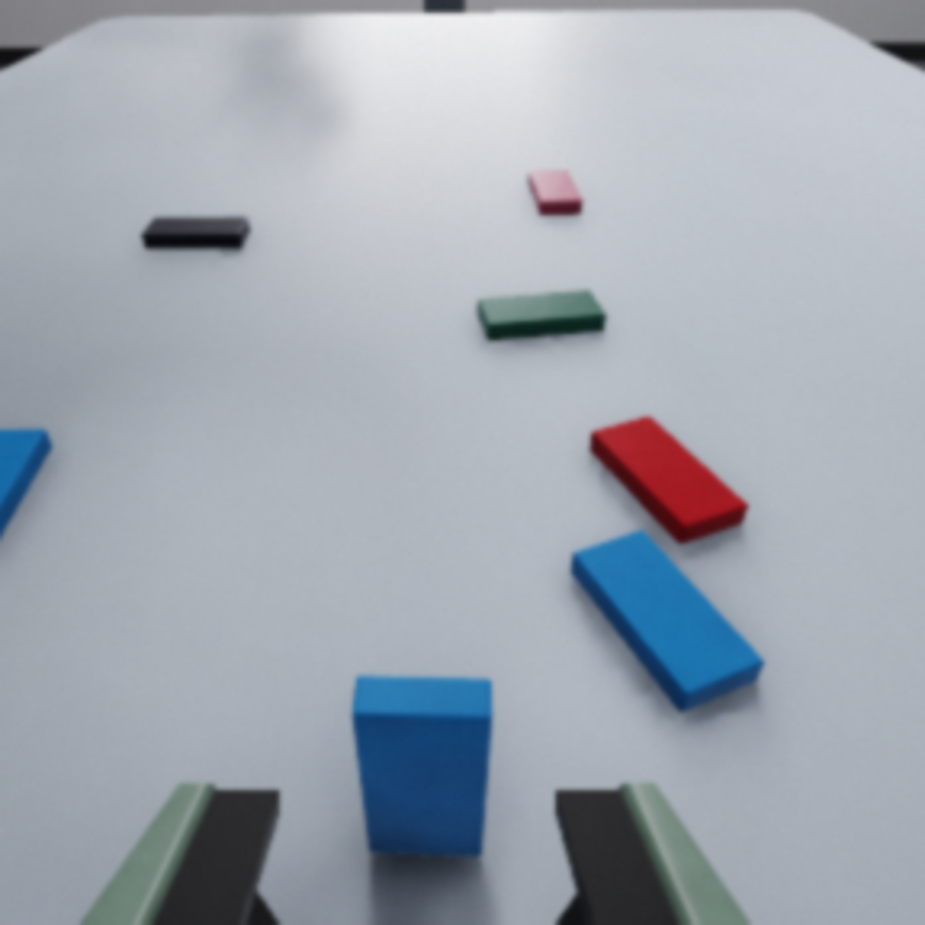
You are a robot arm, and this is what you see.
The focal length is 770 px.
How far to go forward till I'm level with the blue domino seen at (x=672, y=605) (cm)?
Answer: 8.5 centimeters
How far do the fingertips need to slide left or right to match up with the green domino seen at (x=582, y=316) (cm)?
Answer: Right 5.8 centimeters
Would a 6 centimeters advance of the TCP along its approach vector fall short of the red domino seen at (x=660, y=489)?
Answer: Yes
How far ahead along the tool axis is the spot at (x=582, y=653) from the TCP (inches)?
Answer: 3.2 inches
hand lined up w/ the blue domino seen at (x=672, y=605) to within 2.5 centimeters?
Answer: No
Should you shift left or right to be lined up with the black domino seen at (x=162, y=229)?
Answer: Left
